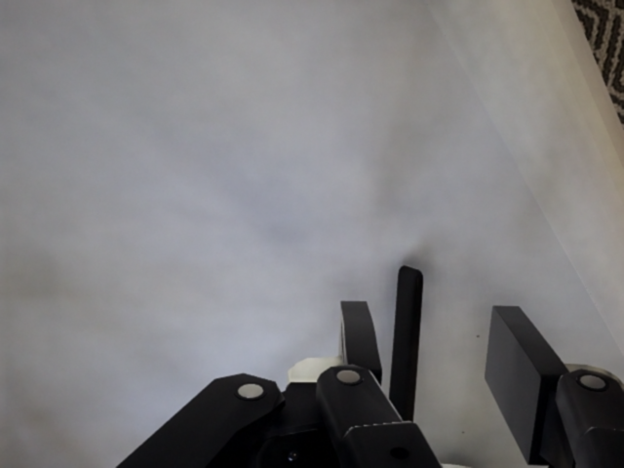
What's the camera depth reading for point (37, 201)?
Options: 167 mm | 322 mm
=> 167 mm
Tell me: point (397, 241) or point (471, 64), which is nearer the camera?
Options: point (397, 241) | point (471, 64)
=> point (471, 64)
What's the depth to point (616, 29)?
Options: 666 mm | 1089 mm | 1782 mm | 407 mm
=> 1089 mm
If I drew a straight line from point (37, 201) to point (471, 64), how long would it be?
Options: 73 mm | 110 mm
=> 110 mm
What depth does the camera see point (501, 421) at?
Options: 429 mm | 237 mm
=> 237 mm
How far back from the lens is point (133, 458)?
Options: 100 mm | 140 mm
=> 100 mm
